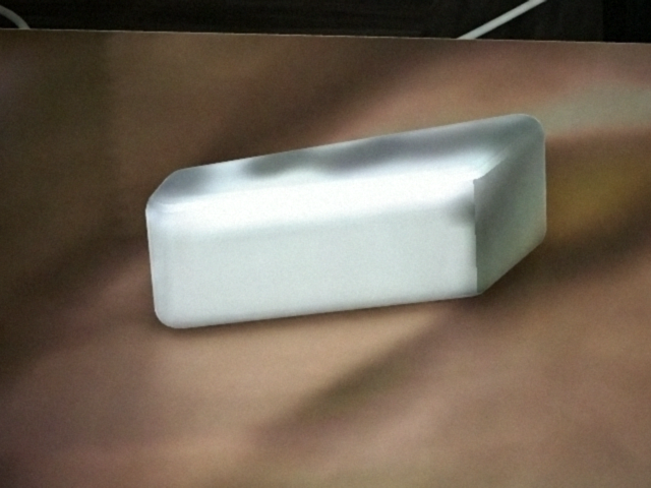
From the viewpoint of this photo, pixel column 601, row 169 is 0.620 m away.
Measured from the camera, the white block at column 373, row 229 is 0.563 m away.
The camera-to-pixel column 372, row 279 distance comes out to 0.568 m.
